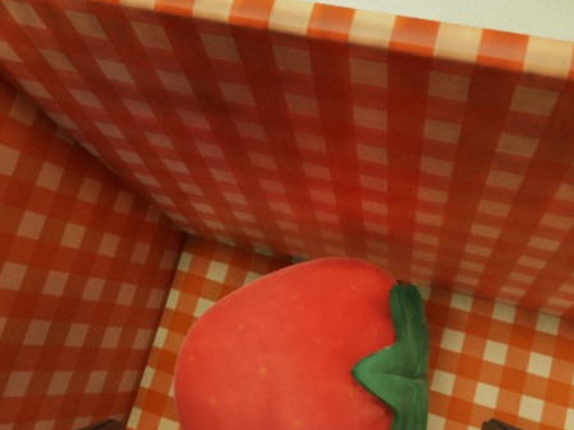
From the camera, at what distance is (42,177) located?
123 mm

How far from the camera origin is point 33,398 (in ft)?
0.433

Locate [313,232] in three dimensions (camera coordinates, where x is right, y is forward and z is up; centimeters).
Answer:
(0.7, 13.7, -0.4)

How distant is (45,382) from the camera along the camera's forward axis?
0.134 meters

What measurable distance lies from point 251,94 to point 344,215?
4.1cm

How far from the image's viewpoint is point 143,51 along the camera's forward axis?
0.292 ft

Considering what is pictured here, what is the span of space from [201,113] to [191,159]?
0.020m

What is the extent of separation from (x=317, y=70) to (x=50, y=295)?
83 millimetres

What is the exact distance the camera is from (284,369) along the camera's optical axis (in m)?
0.102

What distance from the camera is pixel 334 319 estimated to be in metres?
0.105

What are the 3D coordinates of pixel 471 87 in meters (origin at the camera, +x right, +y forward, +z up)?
(0.023, 0.073, 0.016)

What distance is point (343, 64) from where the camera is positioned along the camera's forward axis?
7.7 cm

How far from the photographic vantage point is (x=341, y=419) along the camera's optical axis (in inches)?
3.96

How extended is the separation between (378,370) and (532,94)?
0.177 feet

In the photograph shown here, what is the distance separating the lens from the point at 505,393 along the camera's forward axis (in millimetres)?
142

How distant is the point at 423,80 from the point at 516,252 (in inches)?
2.10

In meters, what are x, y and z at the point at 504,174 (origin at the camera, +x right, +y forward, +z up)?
(0.034, 0.089, 0.006)
